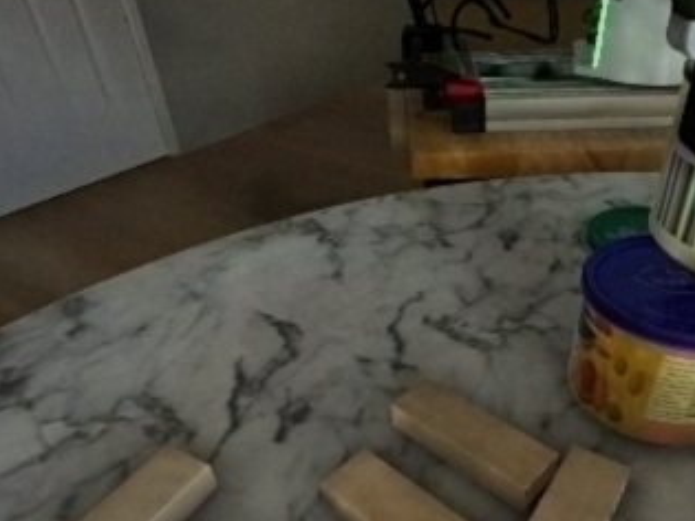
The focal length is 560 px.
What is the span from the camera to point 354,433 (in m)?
0.26

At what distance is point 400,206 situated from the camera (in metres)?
0.47

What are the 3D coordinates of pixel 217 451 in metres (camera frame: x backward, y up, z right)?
(-0.260, -0.092, -0.059)

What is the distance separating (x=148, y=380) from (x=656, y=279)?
26.3cm

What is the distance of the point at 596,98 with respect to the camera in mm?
665

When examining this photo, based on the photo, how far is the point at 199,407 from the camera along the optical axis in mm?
288

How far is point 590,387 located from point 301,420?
14.1cm

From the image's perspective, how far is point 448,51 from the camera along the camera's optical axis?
91.8 cm

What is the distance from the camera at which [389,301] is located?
0.35m

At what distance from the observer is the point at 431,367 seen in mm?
294

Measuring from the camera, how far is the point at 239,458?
25.4 cm

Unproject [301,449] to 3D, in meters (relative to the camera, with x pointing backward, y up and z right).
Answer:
(-0.254, -0.091, -0.020)

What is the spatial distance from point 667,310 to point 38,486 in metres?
0.28
